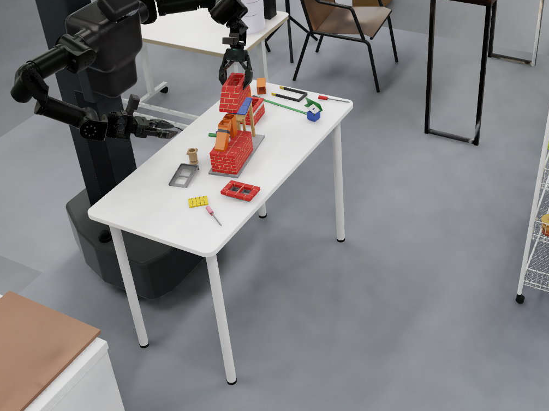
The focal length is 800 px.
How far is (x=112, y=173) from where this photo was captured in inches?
145.89

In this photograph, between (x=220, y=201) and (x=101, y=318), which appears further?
(x=101, y=318)

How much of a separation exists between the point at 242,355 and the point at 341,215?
0.901m

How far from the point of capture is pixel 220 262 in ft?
13.219

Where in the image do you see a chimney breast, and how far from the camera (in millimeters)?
[220,163], 3227 millimeters

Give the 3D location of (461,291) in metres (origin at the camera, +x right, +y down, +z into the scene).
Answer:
(0.876, 0.405, 3.735)

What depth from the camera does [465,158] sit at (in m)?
4.598

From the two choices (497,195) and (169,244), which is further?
(497,195)

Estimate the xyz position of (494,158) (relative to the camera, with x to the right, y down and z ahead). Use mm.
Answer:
(1269, -269, 4578)

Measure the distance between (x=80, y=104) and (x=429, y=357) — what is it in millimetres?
1880

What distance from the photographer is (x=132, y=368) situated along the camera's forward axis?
351.2 cm

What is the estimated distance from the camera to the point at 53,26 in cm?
334.4

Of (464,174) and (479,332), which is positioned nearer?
(479,332)

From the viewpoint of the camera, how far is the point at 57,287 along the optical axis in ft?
13.023

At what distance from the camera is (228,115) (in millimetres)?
3279

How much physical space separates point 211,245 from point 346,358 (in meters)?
0.936

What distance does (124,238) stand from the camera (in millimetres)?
3737

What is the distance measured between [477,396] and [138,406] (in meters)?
1.394
